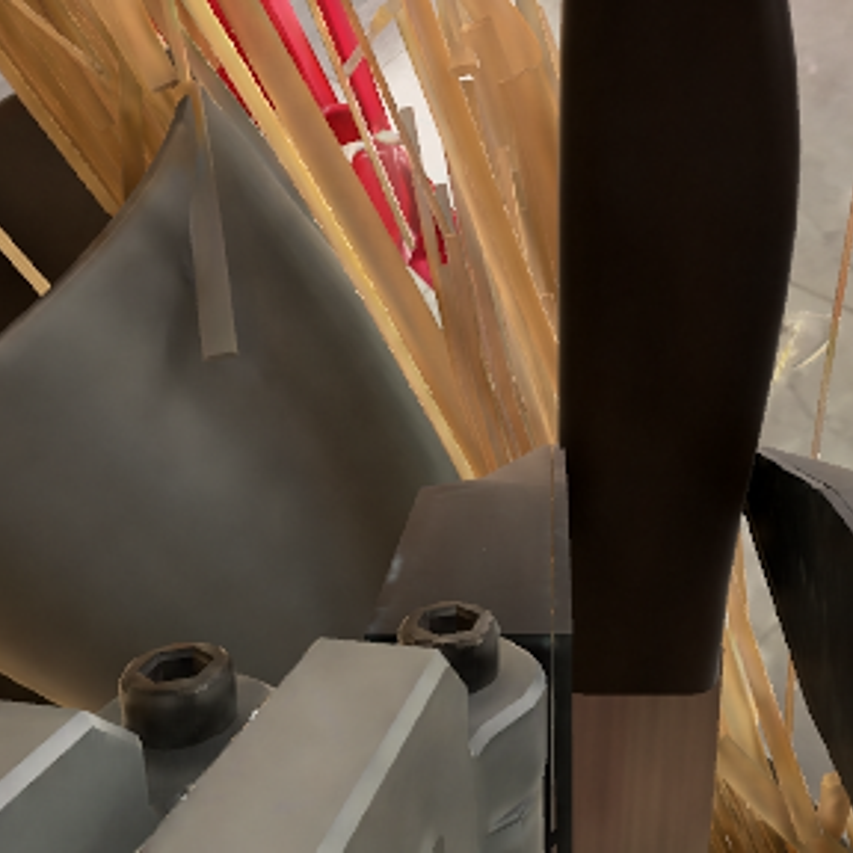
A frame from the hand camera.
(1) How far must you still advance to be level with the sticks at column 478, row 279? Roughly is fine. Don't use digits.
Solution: Three centimetres
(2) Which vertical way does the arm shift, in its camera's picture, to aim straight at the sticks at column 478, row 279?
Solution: Up
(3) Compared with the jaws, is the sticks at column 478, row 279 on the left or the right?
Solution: Left
